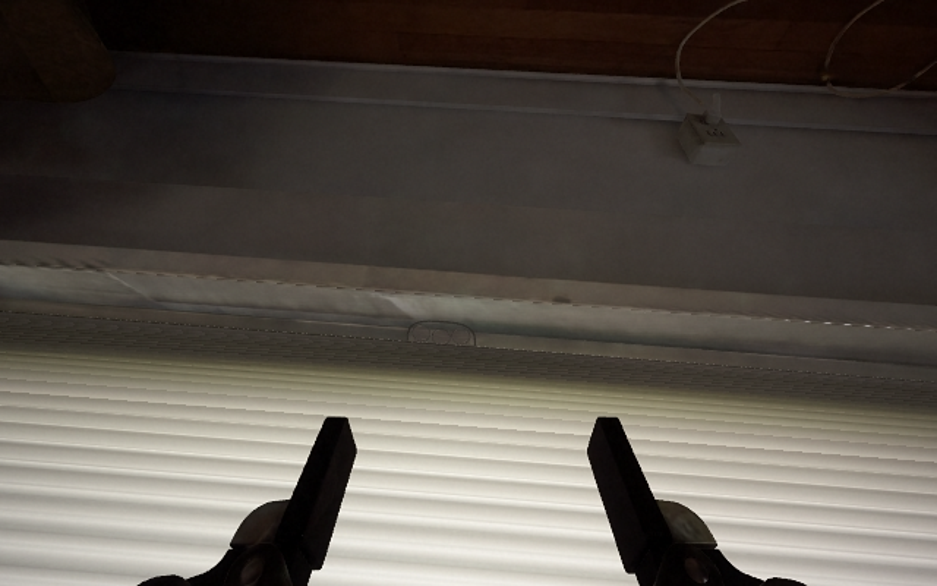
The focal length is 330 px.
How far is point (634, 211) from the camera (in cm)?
54.4
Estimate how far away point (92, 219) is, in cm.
36.5
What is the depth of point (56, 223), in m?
0.36
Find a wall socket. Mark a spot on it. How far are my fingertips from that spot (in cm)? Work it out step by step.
Where the fingertips would meet: at (471, 404), depth ≈ 13.1 cm
Wall socket: at (712, 150), depth ≈ 59.8 cm
Forward = object depth - fingertip depth = 59.8 - 13.1 = 46.7 cm
Right of the fingertips ≈ 43.5 cm
Down from the fingertips ≈ -29.9 cm
Total distance = sqrt(forward^2 + right^2 + down^2) = sqrt(46.7^2 + 43.5^2 + (-29.9)^2) = 70.5 cm
